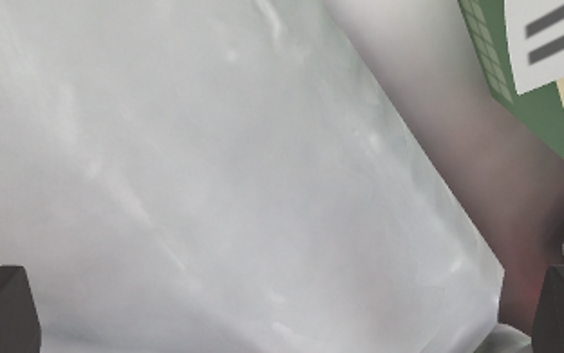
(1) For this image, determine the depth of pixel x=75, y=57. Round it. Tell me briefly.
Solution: Seen from the camera, pixel x=75, y=57 lies at a depth of 18 cm.
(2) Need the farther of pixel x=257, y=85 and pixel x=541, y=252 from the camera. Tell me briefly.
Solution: From the camera's viewpoint, the farther of pixel x=257, y=85 and pixel x=541, y=252 is pixel x=541, y=252.
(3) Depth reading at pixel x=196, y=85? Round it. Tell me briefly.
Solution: Along the camera's viewing axis, pixel x=196, y=85 is 19 cm out.
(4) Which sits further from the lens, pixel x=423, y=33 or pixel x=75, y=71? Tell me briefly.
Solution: Comparing pixel x=75, y=71 with pixel x=423, y=33, the object at greater depth is pixel x=423, y=33.
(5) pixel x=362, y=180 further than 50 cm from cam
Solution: No
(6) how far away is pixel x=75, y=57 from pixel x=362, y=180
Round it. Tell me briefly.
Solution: Straight-line distance, pixel x=362, y=180 to pixel x=75, y=57: 10 cm.
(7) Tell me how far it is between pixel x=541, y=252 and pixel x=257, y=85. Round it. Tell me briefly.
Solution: In the real scene, pixel x=541, y=252 and pixel x=257, y=85 are separated by 18 cm, point to point.
